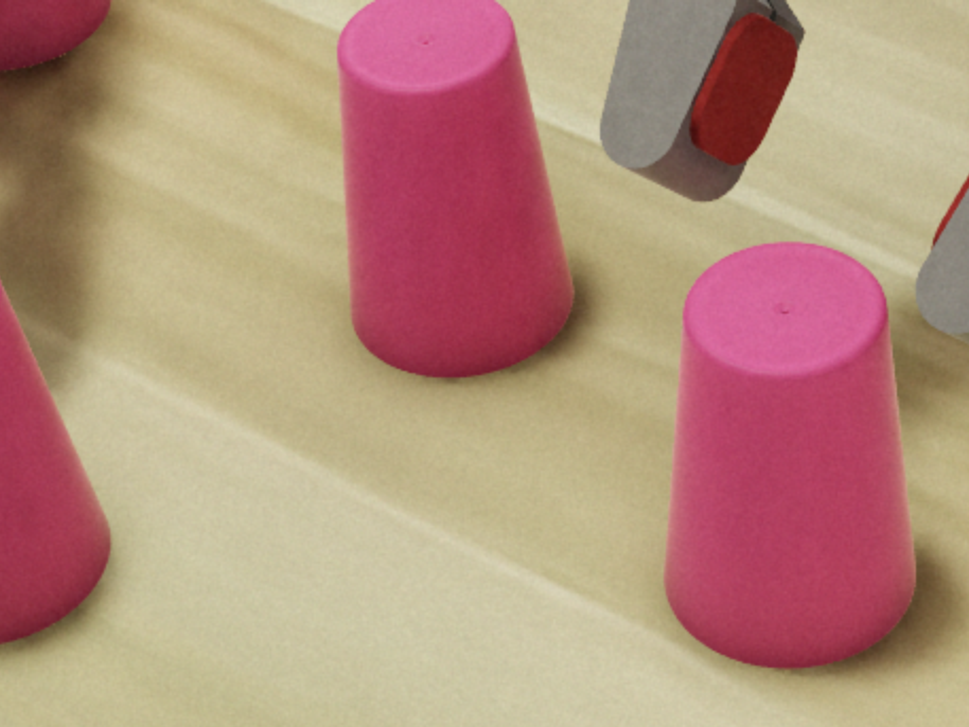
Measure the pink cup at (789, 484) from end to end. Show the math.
Physical size ≈ 9.8 cm
Edges: (789, 241), (789, 669)
Apparent size = 669 − 241 = 428 px
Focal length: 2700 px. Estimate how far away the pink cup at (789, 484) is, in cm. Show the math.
Depth = focal length × physical size / apparent size = 2700 × 9.8 / 428 = 61.8 cm
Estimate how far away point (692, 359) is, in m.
0.57
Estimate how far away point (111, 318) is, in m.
0.72
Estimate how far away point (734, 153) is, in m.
0.59
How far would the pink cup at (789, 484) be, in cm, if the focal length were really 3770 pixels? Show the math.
Depth = focal length × physical size / apparent size = 3770 × 9.8 / 428 = 86.3 cm
